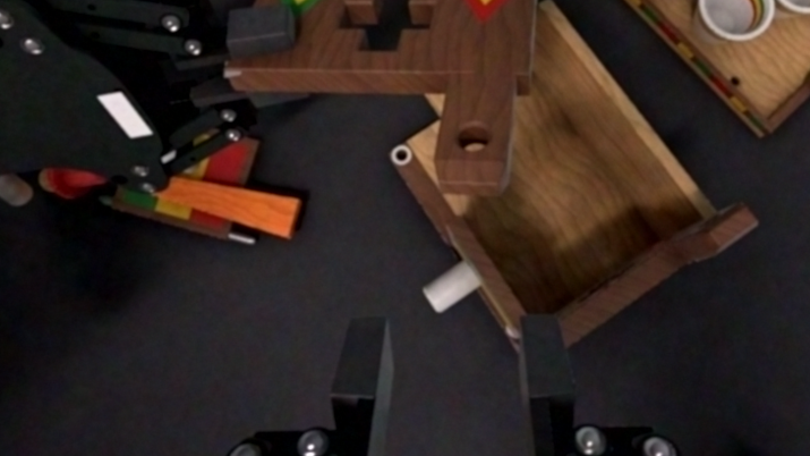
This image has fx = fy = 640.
To grab the wedge, do I steer left or right? Answer: Left.
From the tips of the fingers, how far forward along the approach axis is the wedge? Answer: Roughly 19.0 centimetres.
To get my fingers lined up with the point at (743, 322), which way and how far do I move sideways? Answer: 15.6 centimetres right.
